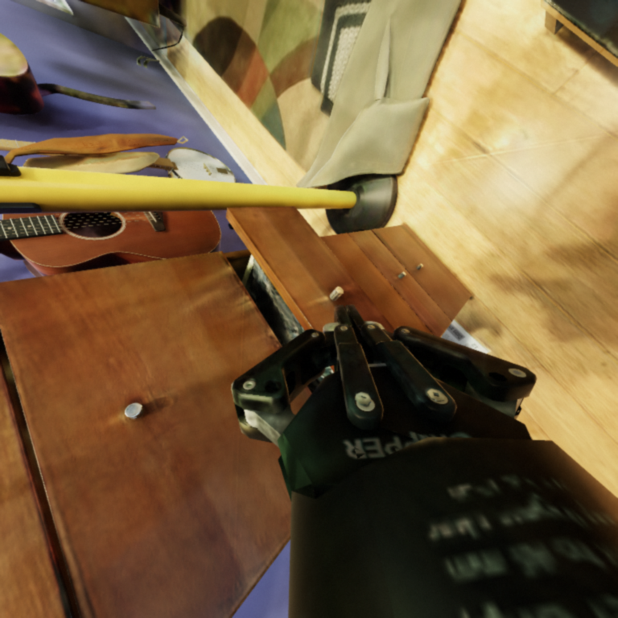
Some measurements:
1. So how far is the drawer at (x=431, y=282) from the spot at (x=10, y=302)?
About 79.3 cm, straight-line.
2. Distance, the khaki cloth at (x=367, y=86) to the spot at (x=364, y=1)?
23.7 cm
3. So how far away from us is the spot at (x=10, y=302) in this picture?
I'd estimate 19.3 cm.
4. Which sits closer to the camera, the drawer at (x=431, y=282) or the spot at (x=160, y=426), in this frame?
The spot at (x=160, y=426) sits closer.
